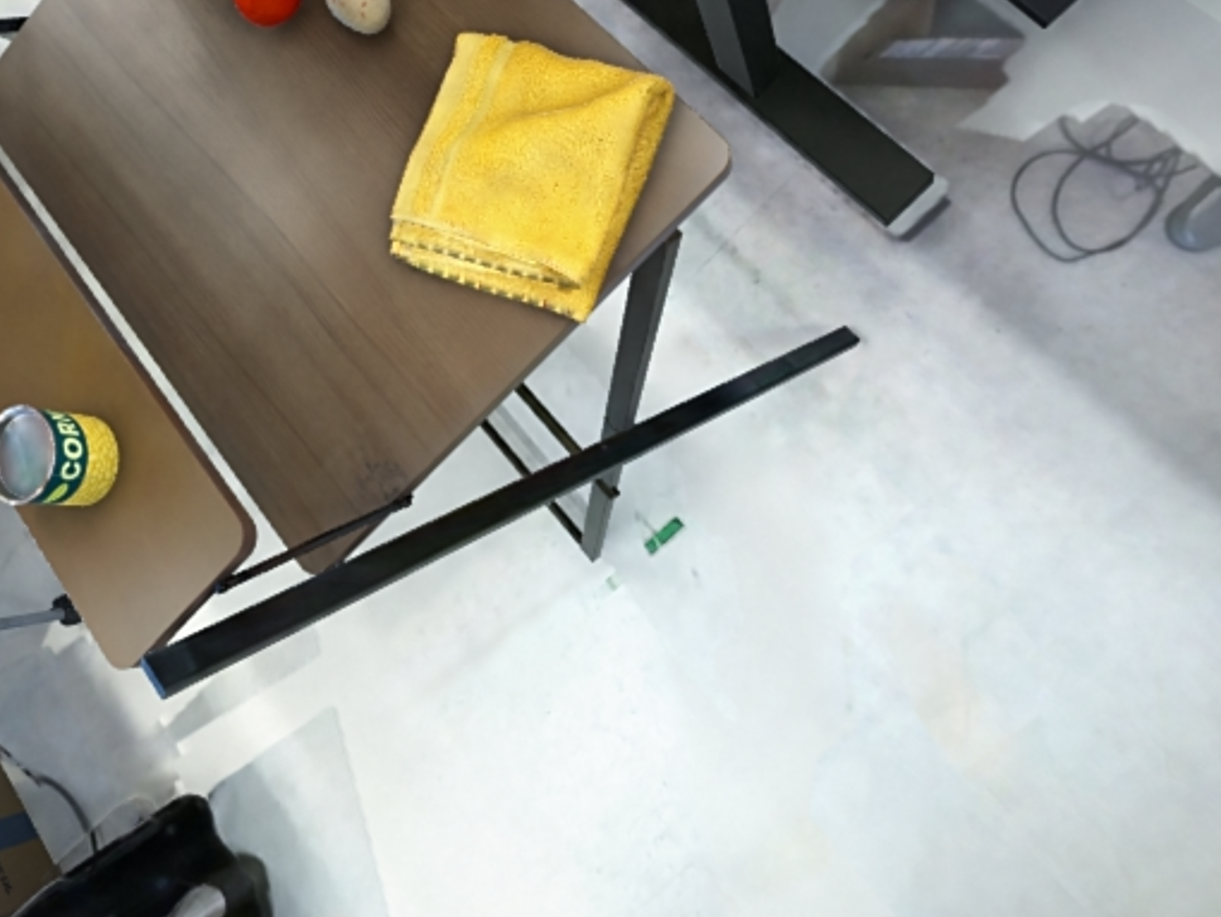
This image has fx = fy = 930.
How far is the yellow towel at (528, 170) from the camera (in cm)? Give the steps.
Physical size: about 17.3 cm
Opposite edges: (488, 291), (566, 58)
Size in the image = sqrt((566 - 488)^2 + (291 - 58)^2) = 246 px
Distance = focal length * physical size / size in the image = 930 * 17.3 / 246 = 65.4 cm
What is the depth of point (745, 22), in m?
1.09
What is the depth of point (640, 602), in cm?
134.8
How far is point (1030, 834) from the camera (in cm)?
114.0
